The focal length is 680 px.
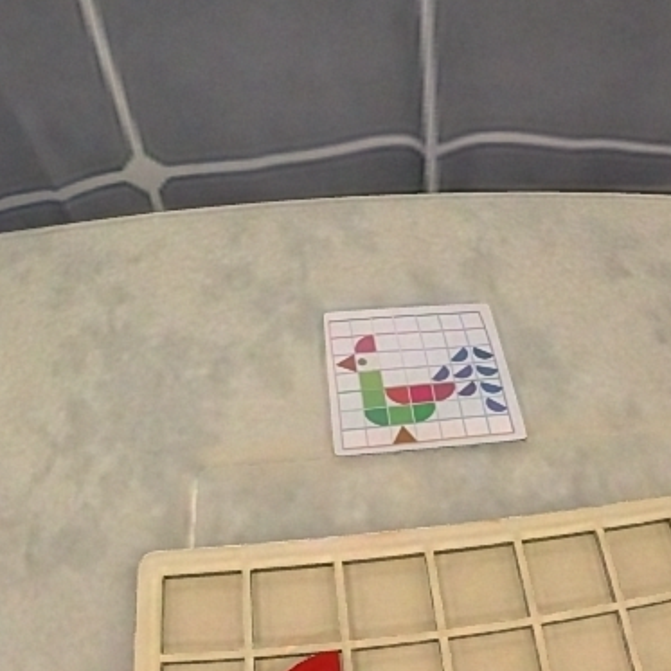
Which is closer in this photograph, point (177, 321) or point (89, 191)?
point (177, 321)

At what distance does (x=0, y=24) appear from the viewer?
276 millimetres

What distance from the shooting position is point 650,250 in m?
0.31

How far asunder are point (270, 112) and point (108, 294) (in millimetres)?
120

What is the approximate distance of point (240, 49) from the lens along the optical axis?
30.5cm

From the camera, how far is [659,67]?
0.30 meters

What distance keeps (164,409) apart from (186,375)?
0.059 ft

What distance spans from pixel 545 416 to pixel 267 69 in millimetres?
206

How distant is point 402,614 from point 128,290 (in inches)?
7.57

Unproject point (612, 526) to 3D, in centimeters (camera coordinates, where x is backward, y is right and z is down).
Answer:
(-20.6, 9.2, 6.2)

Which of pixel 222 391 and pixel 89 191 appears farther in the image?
pixel 89 191

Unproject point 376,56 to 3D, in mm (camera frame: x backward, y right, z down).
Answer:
(-301, 18, -131)

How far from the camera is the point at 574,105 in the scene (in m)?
0.32

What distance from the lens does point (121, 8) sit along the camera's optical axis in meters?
0.29

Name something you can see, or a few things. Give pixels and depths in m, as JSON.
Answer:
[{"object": "hen pattern card", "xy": [398, 400], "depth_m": 0.251}]

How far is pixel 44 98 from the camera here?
312 millimetres

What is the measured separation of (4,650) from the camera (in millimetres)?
190

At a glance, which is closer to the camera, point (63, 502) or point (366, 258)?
point (63, 502)
